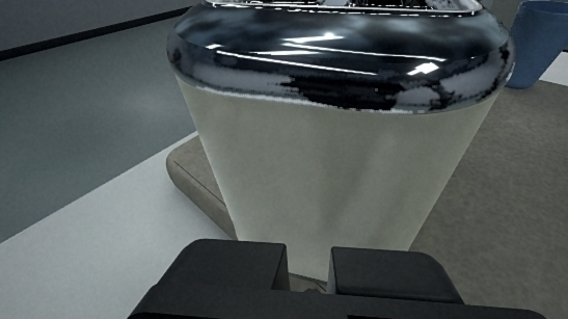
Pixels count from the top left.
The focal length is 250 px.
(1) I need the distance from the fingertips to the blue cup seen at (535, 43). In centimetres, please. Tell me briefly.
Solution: Around 44.3 cm, I'd say.
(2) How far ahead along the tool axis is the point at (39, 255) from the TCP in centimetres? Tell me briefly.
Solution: Looks like 7.6 cm.
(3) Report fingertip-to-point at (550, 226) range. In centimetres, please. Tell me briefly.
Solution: 22.8 cm, roughly.
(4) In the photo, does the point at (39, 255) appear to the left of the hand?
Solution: yes
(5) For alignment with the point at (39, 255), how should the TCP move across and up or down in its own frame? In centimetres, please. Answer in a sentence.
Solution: Move 28.4 cm to the left and 6.1 cm down.
